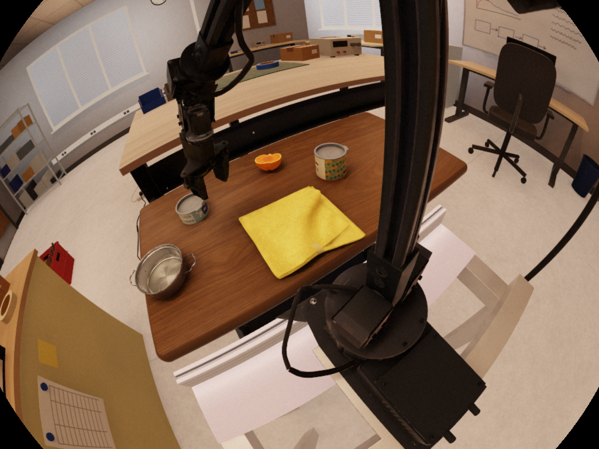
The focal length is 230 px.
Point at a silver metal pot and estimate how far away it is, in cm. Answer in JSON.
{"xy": [167, 266], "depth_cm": 36.5}
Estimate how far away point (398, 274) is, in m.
0.130
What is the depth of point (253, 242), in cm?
38.2
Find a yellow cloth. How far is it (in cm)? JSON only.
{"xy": [321, 227], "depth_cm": 37.5}
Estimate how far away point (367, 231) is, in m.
0.370
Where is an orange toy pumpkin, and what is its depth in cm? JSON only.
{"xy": [269, 164], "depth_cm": 48.8}
